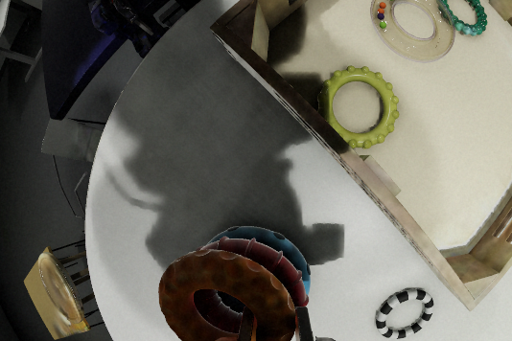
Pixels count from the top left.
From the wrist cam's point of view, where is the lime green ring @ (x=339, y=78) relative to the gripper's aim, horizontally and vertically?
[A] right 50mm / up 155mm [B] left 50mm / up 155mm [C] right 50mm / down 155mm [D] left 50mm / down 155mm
[A]
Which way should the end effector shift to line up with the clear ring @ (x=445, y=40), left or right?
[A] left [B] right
[B]
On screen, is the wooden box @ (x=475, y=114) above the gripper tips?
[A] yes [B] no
[A]
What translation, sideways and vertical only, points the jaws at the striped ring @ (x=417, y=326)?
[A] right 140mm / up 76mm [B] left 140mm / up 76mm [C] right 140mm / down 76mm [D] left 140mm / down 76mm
[C]
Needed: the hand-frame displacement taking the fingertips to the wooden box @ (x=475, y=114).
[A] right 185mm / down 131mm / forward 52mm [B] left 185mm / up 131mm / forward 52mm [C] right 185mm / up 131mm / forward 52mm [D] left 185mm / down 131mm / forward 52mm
[C]
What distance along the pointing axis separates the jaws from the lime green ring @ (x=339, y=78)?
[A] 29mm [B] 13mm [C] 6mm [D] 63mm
[D]
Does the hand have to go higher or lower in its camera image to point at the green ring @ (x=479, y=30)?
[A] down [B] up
[B]
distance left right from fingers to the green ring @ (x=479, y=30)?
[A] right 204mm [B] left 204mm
[A]
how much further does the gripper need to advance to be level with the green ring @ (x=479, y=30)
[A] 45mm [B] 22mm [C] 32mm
[A]
